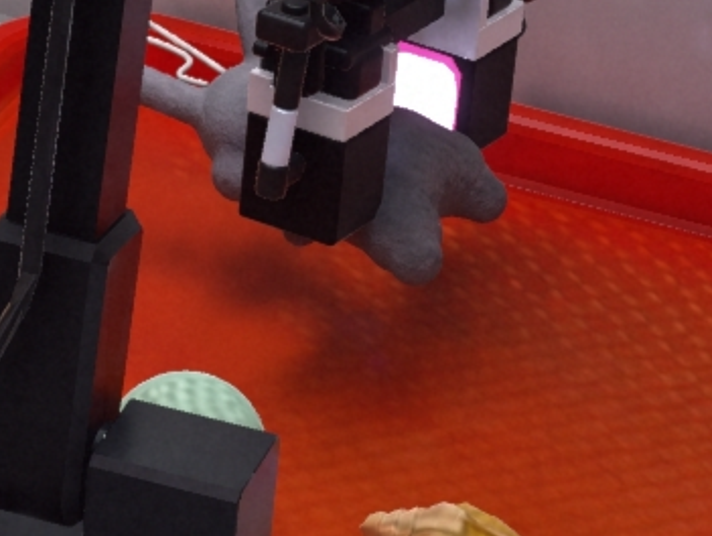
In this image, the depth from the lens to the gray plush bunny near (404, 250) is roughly 1.4 meters.
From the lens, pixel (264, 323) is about 1.5 meters away.
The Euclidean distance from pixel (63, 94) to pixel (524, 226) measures 0.4 meters.
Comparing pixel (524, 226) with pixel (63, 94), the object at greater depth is pixel (524, 226).
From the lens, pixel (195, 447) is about 1.2 meters away.
